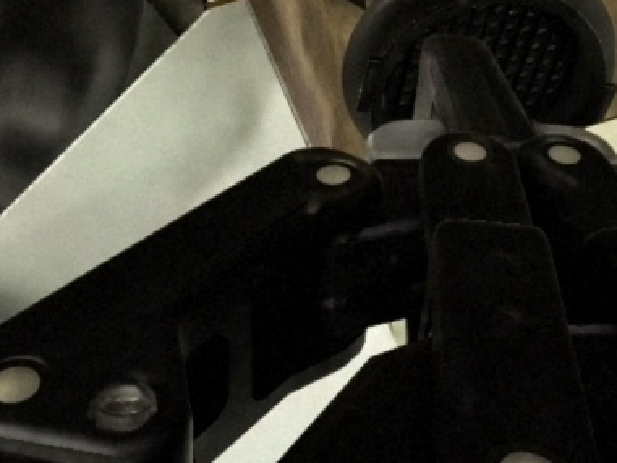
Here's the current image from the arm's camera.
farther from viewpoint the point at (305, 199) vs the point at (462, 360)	point at (305, 199)
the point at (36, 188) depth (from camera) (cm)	21.9
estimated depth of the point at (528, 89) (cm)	29.7
